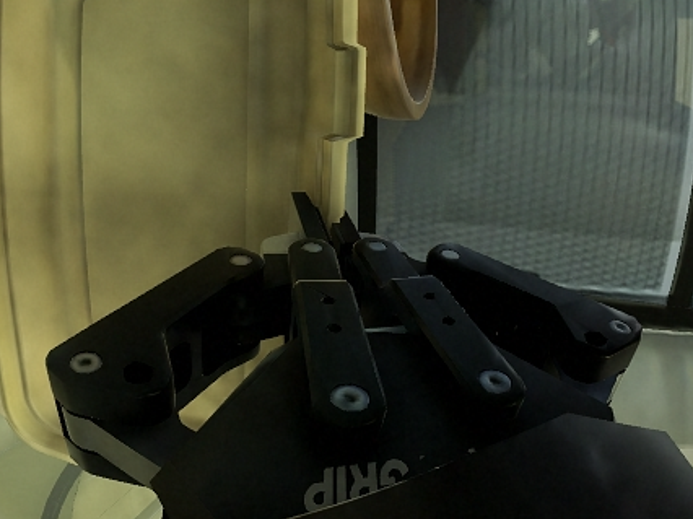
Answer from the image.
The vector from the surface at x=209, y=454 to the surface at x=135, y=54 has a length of 149 mm.
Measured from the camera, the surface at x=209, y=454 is 73 mm away.
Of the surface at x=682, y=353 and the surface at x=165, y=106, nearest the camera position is the surface at x=165, y=106.
